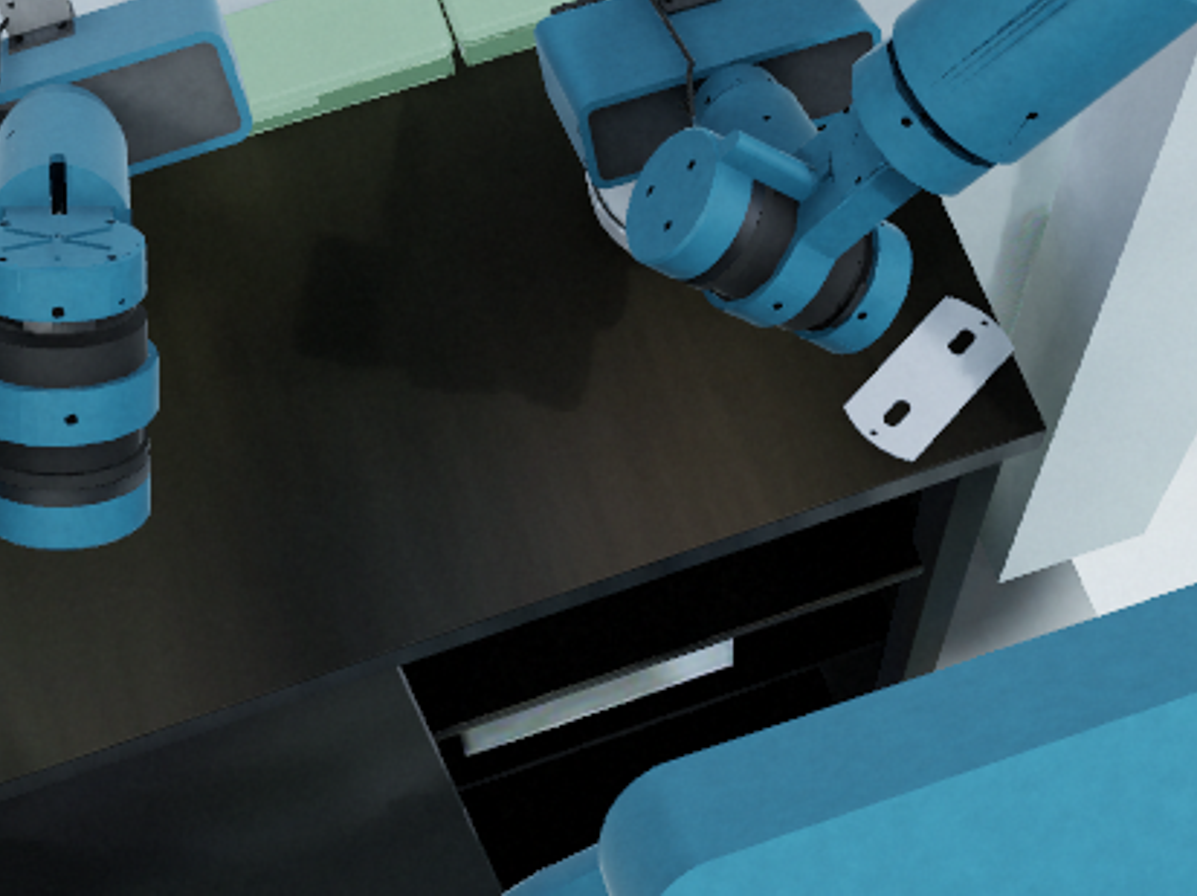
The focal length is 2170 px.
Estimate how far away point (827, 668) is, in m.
1.835
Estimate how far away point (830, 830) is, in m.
0.396
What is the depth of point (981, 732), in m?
0.411
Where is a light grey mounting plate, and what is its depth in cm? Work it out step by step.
Pixel: (911, 366)
Edge pixels: (895, 348), (961, 408)
Span in the image = √((961 - 895)² + (408 - 348)²) = 89 px
True span ≈ 4.4 cm
Depth = focal length × true span / span in the image = 2170 × 4.4 / 89 = 107.3 cm
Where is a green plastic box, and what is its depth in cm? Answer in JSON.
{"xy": [276, 56], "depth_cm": 110.1}
